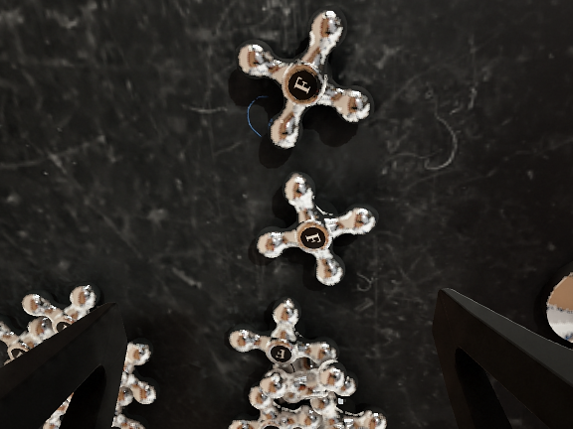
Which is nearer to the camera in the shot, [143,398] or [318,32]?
[318,32]

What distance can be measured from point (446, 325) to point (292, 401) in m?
0.21

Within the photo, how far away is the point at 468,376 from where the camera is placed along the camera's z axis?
101 millimetres

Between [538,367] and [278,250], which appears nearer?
[538,367]

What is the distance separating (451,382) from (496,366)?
0.079 ft

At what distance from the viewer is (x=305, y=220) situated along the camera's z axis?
0.23 metres

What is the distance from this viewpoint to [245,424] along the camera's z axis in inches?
12.18

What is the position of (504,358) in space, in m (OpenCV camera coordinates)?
(0.039, 0.026, 0.082)

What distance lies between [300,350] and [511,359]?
20.1 cm

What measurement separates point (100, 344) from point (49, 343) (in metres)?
0.01

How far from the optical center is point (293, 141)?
21.6 centimetres

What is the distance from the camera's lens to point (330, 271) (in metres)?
0.24

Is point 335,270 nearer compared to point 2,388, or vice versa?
point 2,388

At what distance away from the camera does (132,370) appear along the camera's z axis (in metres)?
0.31

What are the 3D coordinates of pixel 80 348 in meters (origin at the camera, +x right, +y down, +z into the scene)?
(-0.040, 0.026, 0.090)

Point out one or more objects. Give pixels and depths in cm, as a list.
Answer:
- chrome cross handle (296, 75): 20.0 cm

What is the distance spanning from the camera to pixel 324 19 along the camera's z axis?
0.621ft

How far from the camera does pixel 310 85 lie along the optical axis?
0.659ft
